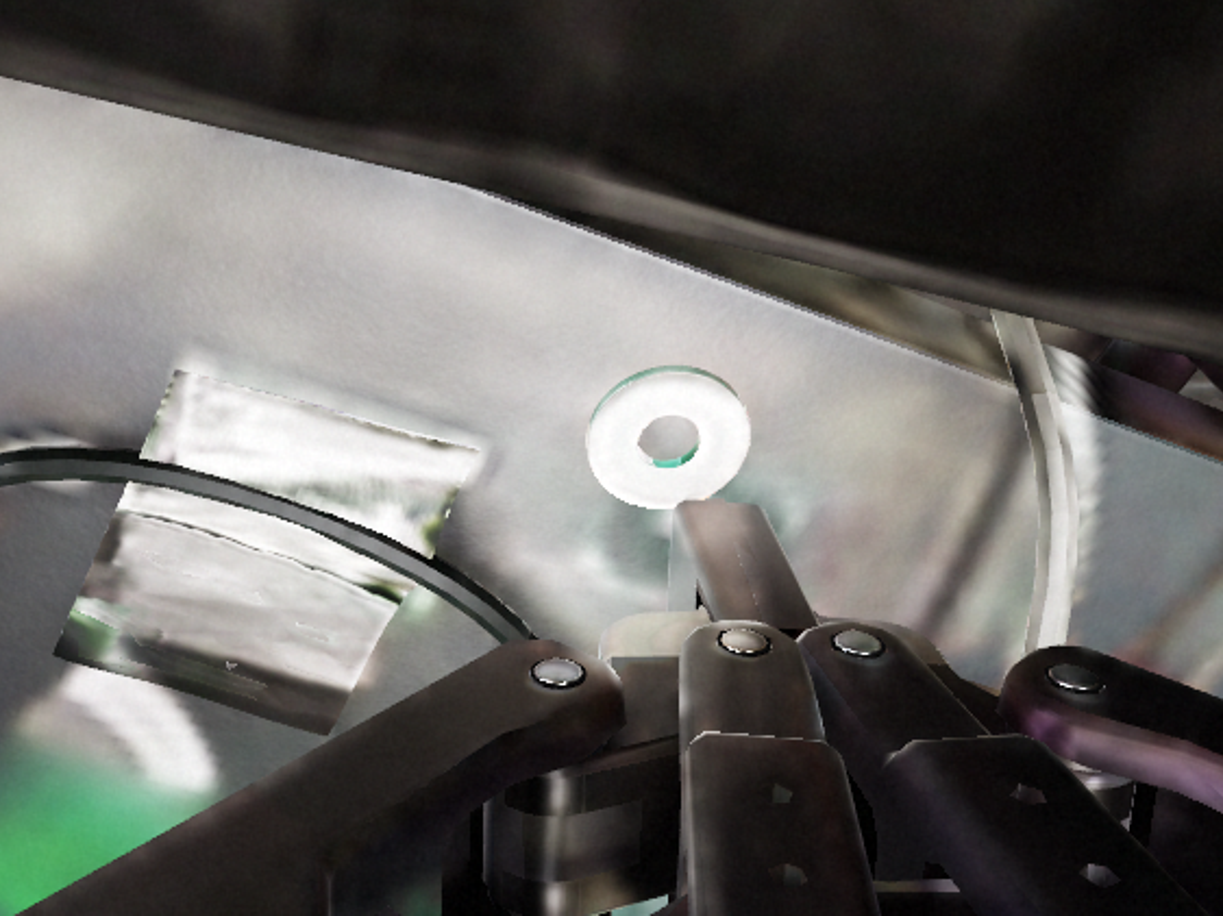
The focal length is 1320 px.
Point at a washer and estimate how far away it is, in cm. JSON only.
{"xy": [653, 481], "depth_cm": 16.8}
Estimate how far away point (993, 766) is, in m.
0.10
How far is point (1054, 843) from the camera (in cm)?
8.9
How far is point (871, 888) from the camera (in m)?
0.09
